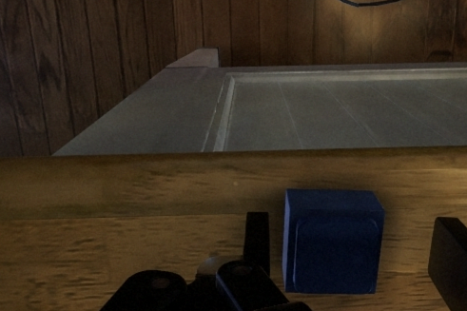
Report the depth value at the blue toy block near [323, 246]. Approx. 16.6 centimeters.
Judging by the image, how wide do you think the blue toy block near [323, 246] is? Approx. 3.3 centimeters.
